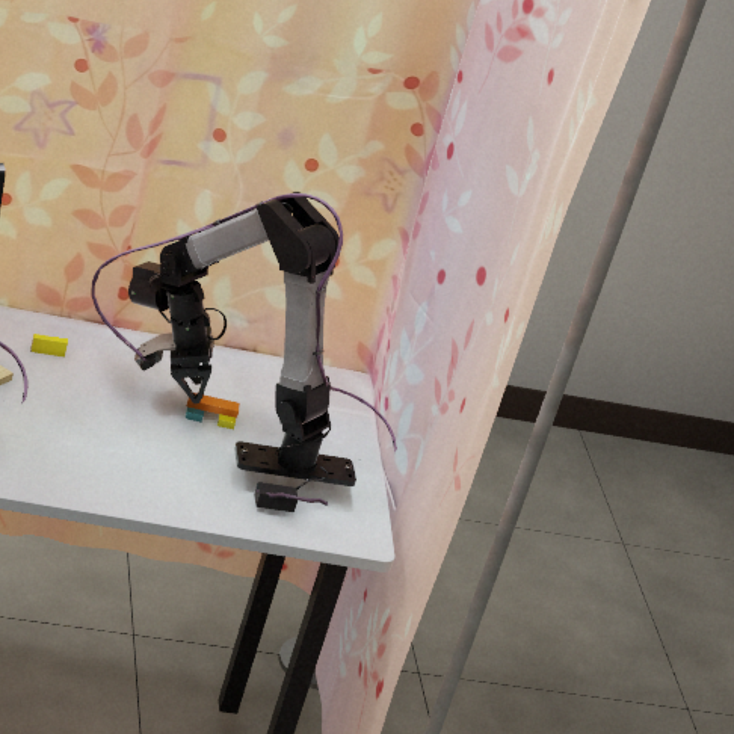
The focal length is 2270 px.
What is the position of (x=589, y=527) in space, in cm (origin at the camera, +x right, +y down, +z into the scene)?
(52.5, 37.9, 535.6)

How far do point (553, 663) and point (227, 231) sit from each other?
1599 mm

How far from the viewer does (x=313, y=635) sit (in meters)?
3.758

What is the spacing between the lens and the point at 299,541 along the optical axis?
3609 mm

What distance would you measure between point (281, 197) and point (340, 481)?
18.88 inches

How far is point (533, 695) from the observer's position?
4.722m

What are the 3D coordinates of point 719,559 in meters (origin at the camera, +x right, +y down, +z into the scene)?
(0.835, 0.456, 5.391)

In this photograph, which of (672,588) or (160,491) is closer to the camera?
(160,491)

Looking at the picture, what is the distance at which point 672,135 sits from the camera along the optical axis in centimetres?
535.7

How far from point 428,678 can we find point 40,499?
138.9 centimetres

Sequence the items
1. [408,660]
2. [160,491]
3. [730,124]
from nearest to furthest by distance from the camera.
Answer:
1. [160,491]
2. [408,660]
3. [730,124]

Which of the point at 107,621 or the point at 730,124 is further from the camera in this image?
the point at 730,124

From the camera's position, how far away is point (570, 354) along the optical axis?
10.724 feet

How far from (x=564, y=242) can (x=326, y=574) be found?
196.1 cm

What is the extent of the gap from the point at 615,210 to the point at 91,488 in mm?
976

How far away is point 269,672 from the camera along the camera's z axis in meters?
4.546

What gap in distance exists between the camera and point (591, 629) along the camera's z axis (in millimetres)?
4992

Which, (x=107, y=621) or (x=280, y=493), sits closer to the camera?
(x=280, y=493)

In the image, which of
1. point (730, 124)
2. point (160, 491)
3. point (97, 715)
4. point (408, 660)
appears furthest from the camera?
point (730, 124)

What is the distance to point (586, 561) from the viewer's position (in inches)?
205.78

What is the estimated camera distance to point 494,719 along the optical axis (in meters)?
4.615

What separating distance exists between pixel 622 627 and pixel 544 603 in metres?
0.181

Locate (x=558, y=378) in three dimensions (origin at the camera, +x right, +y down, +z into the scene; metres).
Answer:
(0.277, 0.016, 3.290)
